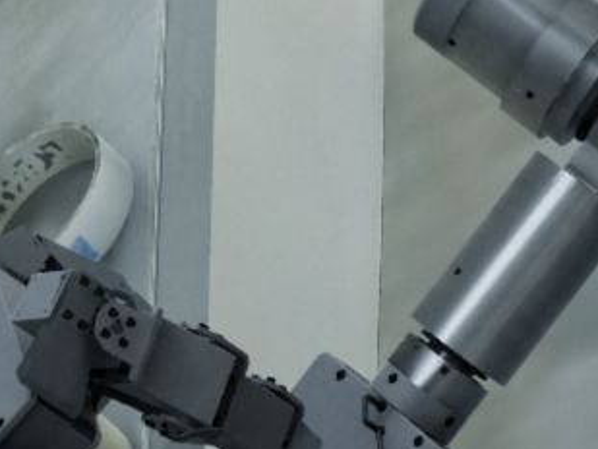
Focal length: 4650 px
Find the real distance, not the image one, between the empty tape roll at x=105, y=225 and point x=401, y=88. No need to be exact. Approximately 2 feet.
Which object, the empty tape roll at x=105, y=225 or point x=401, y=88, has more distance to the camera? Point x=401, y=88.
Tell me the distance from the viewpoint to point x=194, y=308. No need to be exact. Approximately 7 feet.
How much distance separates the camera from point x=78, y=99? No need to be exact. Approximately 7 feet.
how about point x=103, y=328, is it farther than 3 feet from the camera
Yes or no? Yes.
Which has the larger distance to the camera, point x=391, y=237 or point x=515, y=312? Point x=391, y=237.
